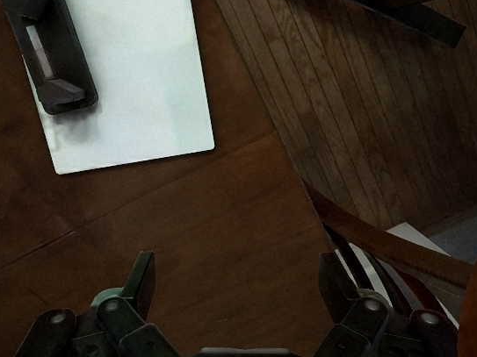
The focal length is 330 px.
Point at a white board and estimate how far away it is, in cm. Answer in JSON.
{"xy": [93, 95], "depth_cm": 37.8}
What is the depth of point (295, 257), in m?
0.461
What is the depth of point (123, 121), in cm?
40.0
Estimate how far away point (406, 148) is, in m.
1.234
